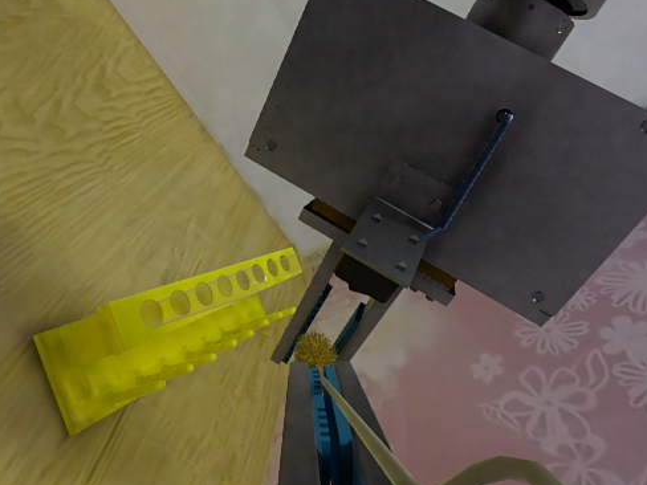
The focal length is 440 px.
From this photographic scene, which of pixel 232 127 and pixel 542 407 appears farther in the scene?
pixel 232 127

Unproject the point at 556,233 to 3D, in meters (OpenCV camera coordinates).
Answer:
(0.086, -0.003, 0.169)

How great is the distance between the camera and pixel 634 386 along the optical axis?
37.4cm

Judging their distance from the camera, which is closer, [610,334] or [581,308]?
[610,334]

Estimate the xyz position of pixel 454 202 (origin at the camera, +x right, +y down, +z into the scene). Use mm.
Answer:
(48, -15, 166)

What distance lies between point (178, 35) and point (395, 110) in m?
0.500

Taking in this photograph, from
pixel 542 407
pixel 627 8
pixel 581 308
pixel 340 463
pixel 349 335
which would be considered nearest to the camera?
pixel 340 463

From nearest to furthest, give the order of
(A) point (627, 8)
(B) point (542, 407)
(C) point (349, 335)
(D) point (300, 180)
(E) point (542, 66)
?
1. (E) point (542, 66)
2. (D) point (300, 180)
3. (C) point (349, 335)
4. (B) point (542, 407)
5. (A) point (627, 8)

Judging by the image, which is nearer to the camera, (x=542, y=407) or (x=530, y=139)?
(x=530, y=139)

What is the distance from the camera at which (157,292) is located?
1.077 ft

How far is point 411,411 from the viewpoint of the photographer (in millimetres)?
460

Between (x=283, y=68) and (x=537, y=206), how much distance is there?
11.1cm

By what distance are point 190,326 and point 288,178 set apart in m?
0.318

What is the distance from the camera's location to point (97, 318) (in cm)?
30.9

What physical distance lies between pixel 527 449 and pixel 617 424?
2.77 inches

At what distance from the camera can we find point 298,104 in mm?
177

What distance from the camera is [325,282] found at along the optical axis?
0.209 meters

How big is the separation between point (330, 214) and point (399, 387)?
1.161 ft

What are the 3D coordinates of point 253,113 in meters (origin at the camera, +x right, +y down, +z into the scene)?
(-0.101, -0.183, 0.612)

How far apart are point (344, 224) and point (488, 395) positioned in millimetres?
323

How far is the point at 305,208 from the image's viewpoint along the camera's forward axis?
0.194 m

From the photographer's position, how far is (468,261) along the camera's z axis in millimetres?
180

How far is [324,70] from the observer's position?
0.560 feet
